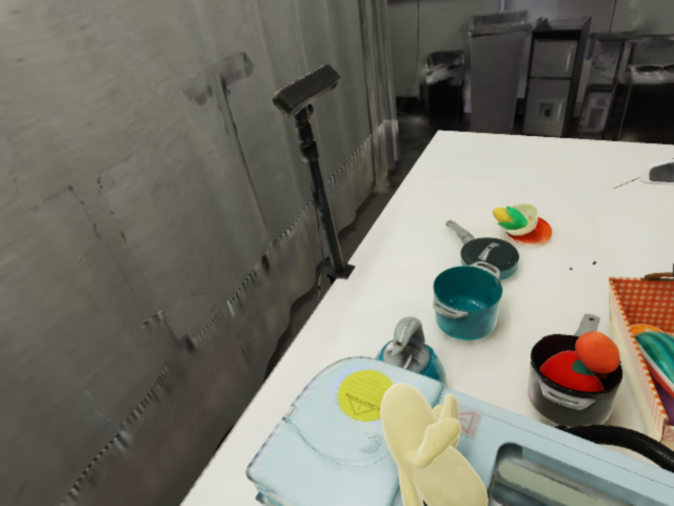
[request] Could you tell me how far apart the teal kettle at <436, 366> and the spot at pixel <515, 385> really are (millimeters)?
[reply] 137
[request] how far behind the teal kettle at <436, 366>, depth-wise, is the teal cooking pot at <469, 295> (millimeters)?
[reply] 170
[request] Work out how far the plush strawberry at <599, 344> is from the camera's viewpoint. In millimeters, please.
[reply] 582
